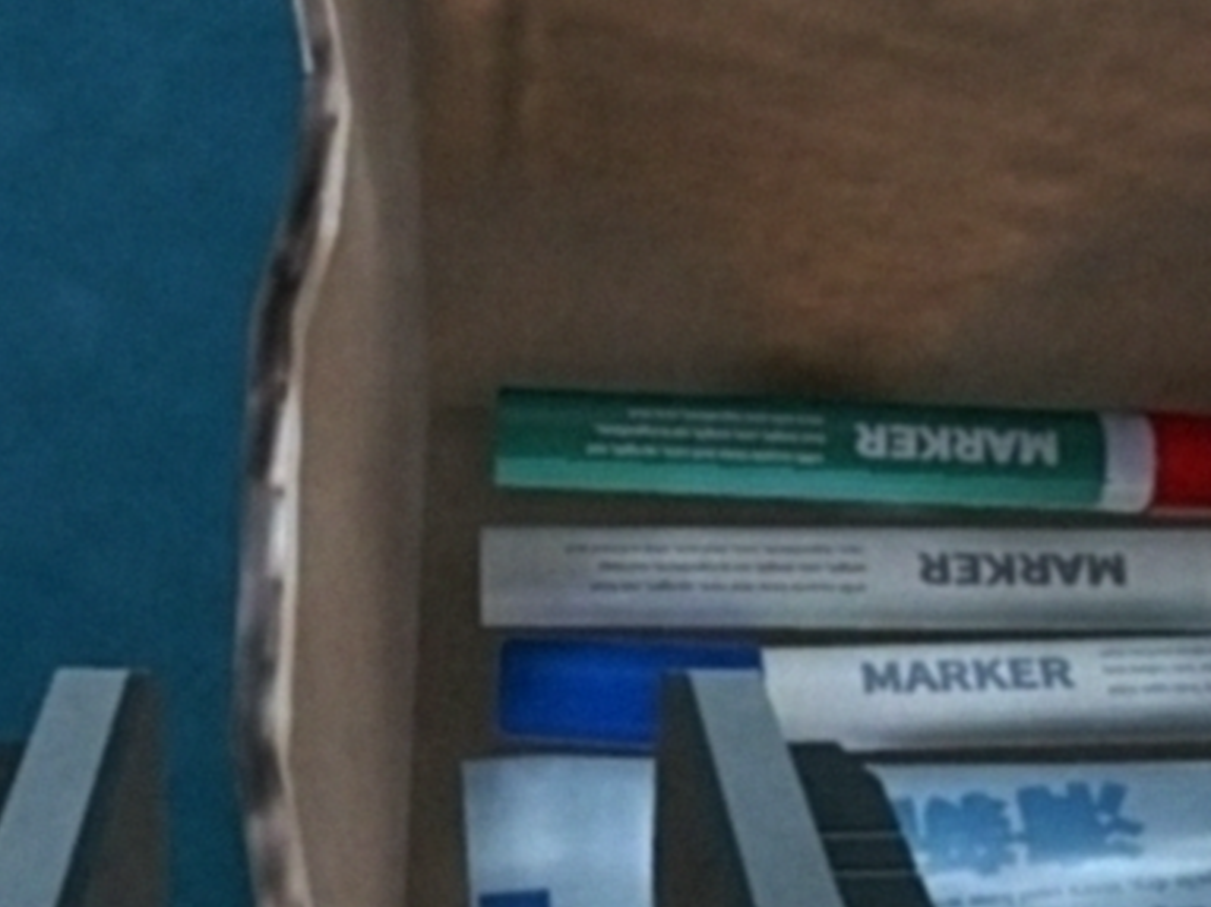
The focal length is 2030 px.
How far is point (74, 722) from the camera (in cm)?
13.5
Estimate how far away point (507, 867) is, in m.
0.286
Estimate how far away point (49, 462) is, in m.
0.324
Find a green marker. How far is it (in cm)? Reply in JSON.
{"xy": [1092, 475], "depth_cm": 30.3}
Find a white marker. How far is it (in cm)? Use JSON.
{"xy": [671, 560], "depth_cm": 29.6}
